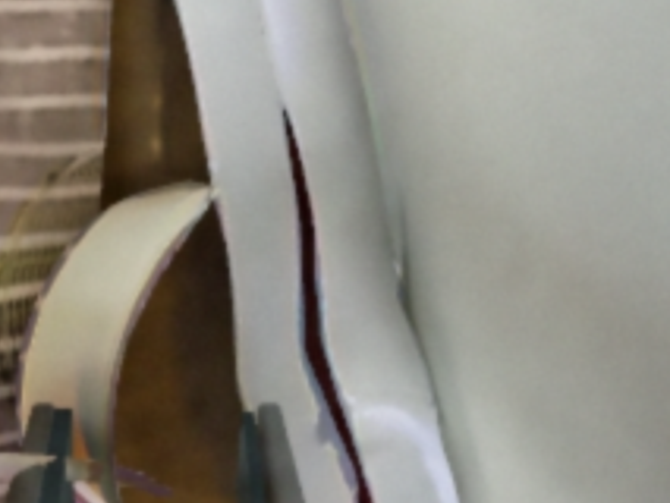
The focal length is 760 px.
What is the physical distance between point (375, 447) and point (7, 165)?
103 mm

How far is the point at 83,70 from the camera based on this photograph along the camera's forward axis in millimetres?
151

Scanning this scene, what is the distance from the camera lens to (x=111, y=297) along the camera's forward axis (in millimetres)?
132

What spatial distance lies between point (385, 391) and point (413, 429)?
0.041 ft

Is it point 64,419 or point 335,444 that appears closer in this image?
point 64,419

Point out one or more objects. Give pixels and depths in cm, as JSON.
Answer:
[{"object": "cream tape roll", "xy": [92, 268], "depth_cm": 13.9}]

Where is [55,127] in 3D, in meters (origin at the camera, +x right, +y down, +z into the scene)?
(-0.057, -0.025, 0.147)

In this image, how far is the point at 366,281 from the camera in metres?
0.178

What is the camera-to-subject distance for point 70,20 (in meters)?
0.148

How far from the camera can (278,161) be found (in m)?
0.153

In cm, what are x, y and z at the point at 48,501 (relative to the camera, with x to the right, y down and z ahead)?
(-4.3, 3.8, 10.9)

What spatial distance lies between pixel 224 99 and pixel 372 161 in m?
0.044

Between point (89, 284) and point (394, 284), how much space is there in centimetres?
7.5

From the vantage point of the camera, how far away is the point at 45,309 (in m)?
0.138

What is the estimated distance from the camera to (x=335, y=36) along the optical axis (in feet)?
0.539

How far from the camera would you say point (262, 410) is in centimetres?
13.2
